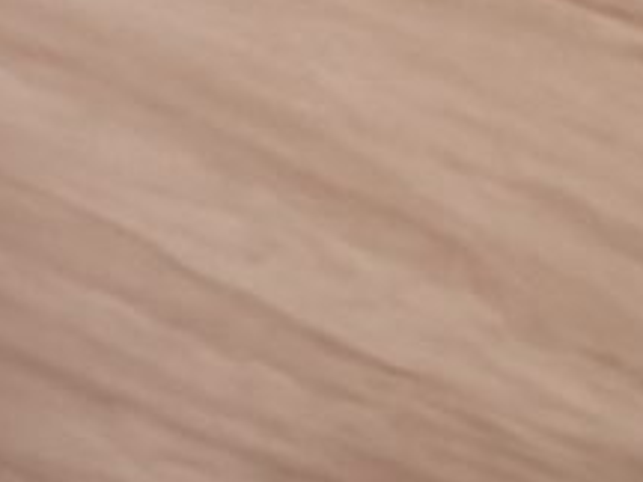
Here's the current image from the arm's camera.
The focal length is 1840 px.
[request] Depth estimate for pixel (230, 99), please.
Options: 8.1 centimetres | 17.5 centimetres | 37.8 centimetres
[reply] 17.5 centimetres
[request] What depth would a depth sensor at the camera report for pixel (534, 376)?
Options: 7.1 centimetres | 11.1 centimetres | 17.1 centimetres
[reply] 17.1 centimetres
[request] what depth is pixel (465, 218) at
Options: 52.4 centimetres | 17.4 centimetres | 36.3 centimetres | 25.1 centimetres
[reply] 17.4 centimetres
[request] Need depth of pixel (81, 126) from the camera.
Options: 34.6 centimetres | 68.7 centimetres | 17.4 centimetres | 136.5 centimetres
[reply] 17.4 centimetres
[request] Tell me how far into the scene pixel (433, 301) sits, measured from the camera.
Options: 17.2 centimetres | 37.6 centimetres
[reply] 17.2 centimetres
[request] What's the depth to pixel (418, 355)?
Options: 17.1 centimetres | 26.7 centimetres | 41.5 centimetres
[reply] 17.1 centimetres
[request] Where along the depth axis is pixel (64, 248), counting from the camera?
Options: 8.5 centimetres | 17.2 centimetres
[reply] 17.2 centimetres
